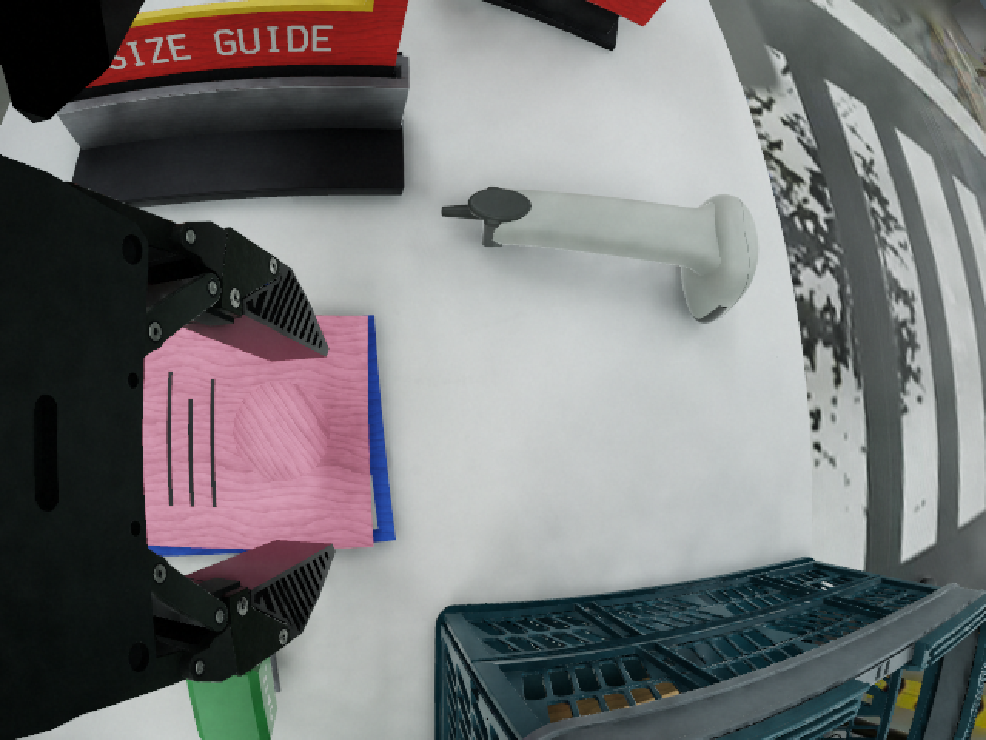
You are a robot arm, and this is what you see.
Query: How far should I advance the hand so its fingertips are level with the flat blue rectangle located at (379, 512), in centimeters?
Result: ~5.0 cm.
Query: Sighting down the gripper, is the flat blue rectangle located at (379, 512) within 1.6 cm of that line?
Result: No.
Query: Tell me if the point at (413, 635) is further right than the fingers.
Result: Yes.
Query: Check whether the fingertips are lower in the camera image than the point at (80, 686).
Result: No.
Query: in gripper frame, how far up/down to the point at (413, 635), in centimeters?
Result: Down: 10.3 cm.
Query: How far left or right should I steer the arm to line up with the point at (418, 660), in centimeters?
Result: Right: 3.0 cm.
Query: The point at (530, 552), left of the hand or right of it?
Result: Right.
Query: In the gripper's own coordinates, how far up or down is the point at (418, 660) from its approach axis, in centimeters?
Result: Down: 11.9 cm.
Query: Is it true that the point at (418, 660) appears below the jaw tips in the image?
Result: Yes.
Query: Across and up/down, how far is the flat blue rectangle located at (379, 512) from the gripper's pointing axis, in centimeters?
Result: Right: 1.4 cm, then down: 3.2 cm.
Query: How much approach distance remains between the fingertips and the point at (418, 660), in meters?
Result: ~0.061 m.
